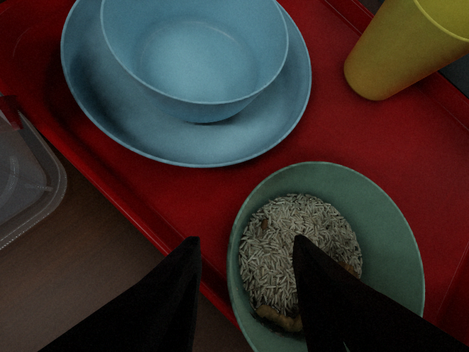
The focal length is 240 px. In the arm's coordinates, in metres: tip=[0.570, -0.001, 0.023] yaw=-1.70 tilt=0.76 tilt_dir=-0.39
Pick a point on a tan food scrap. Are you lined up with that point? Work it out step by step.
Tan food scrap: pixel (286, 324)
Going straight down, the gripper lands at: (230, 249)
Offset right in the image ≈ 0.040 m
Offset up in the image ≈ -0.046 m
Image right, in the arm's axes = (cos(yaw), sin(yaw)) = (cos(-1.70), sin(-1.70)) = (-0.129, -0.992)
Image up, in the arm's axes = (-sin(yaw), cos(yaw)) = (0.992, -0.129)
Move = offset right × image right + offset up × image up = 0.040 × (-0.129, -0.992) + (-0.046) × (0.992, -0.129) = (-0.051, -0.034) m
New position = tip + move = (0.570, -0.001) + (-0.051, -0.034) = (0.519, -0.035) m
Distance to move = √((-0.051)² + (-0.034)²) = 0.061 m
Lined up (within 0.02 m)? 0.061 ≥ 0.02, so no
